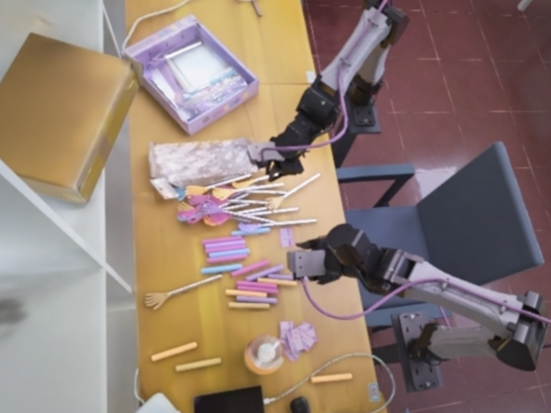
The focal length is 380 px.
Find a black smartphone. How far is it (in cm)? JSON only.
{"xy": [238, 401], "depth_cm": 93.8}
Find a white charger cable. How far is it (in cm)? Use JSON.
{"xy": [265, 401], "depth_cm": 95.1}
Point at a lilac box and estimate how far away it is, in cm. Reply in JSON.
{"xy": [183, 69], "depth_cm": 120.8}
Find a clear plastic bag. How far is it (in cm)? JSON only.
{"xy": [207, 161], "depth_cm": 109.5}
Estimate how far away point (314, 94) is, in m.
0.82
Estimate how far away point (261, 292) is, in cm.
103.2
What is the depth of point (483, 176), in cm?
121.7
